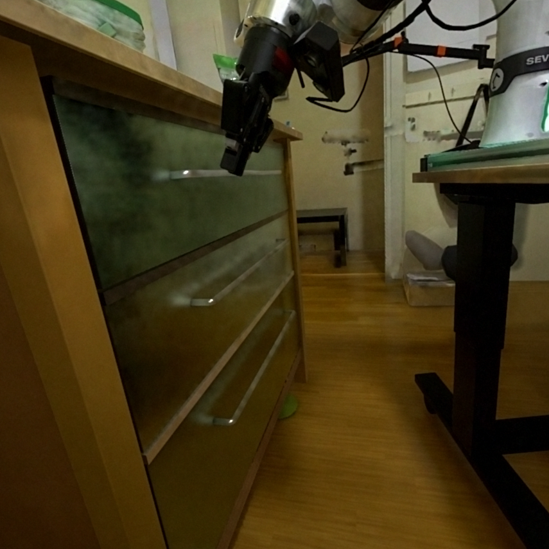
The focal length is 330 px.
**Less than 85 centimetres between the lens and the surface at (151, 109)?**
yep

**In terms of depth, which comes first from the camera: the lowest drawer seen at (211, 438) or the surface at (393, 185)? Use a full sentence.**
Comparing the lowest drawer seen at (211, 438) with the surface at (393, 185), the nearer to the camera is the lowest drawer seen at (211, 438).

**So how far away from us is the surface at (415, 322) in this picture in centimeters? Use a full sentence.**
The distance between the camera and the surface at (415, 322) comes out to 164.7 centimetres.

**how about the surface at (201, 72), is it farther than 370 centimetres from the camera**
nope

